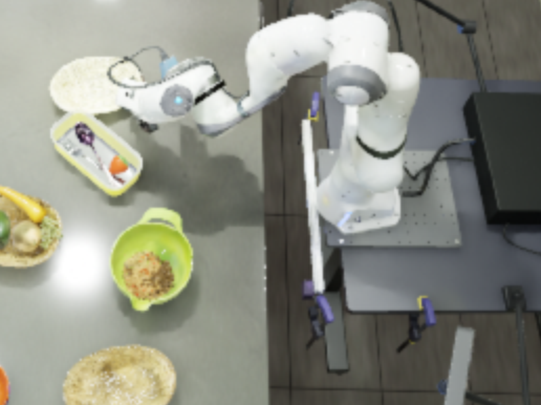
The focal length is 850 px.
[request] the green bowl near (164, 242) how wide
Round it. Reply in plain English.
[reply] Maybe 0.2 m.
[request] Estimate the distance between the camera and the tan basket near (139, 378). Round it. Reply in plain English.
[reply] Approximately 1.8 m.
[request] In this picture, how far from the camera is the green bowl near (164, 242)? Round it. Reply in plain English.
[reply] Depth: 2.0 m.
